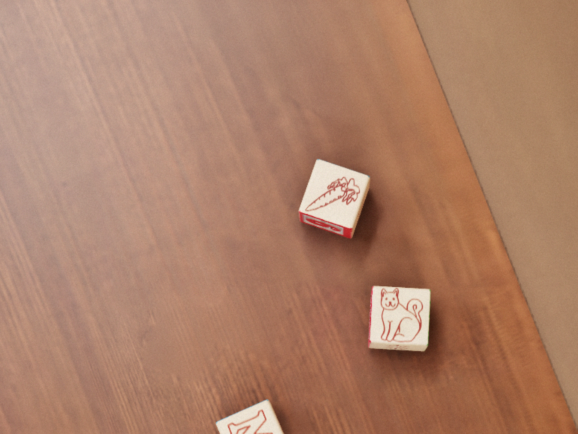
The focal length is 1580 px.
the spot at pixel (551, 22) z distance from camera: 0.59 meters.
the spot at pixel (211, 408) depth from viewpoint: 0.84 meters.
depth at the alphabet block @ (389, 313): 0.81 meters.
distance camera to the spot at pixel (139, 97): 0.87 meters.
